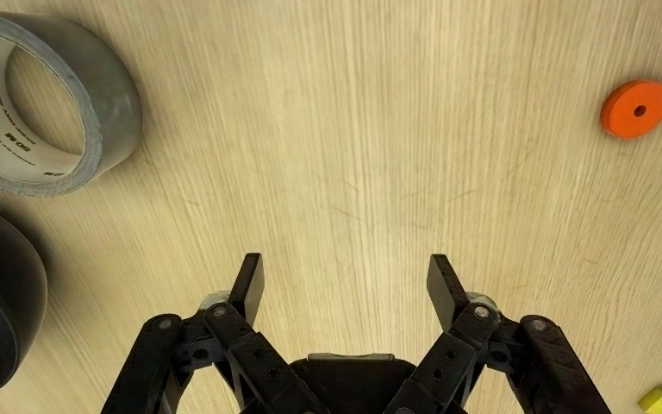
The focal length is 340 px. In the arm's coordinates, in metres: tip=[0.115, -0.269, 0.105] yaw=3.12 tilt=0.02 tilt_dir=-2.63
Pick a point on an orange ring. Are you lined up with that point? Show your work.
Orange ring: pixel (638, 98)
Where the gripper would land: (339, 193)
Gap right in the image ≈ 0.189 m
Gap up in the image ≈ 0.069 m
Image right, in the arm's axes = (cos(yaw), sin(yaw)) = (cos(3.12), sin(3.12)) = (-1.000, 0.022)
Image up, in the arm's axes = (-sin(yaw), cos(yaw)) = (-0.022, -1.000)
Move = gap right × image right + gap up × image up = 0.189 × (-1.000, 0.022) + 0.069 × (-0.022, -1.000) = (-0.191, -0.065) m
Goal = tip + move = (0.115, -0.269) + (-0.191, -0.065) = (-0.076, -0.334) m
Length of the move = √((-0.191)² + (-0.065)²) = 0.202 m
Lined up (within 0.02 m)? 0.202 ≥ 0.02, so no
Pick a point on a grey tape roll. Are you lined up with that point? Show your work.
Grey tape roll: pixel (93, 91)
Where the gripper would land: (339, 193)
Gap right in the image ≈ -0.130 m
Gap up in the image ≈ 0.079 m
Image right, in the arm's axes = (cos(yaw), sin(yaw)) = (cos(3.12), sin(3.12)) = (-1.000, 0.022)
Image up, in the arm's axes = (-sin(yaw), cos(yaw)) = (-0.022, -1.000)
Move = gap right × image right + gap up × image up = -0.130 × (-1.000, 0.022) + 0.079 × (-0.022, -1.000) = (0.128, -0.082) m
Goal = tip + move = (0.115, -0.269) + (0.128, -0.082) = (0.243, -0.351) m
Length of the move = √(0.128² + (-0.082)²) = 0.152 m
Lined up (within 0.02 m)? 0.152 ≥ 0.02, so no
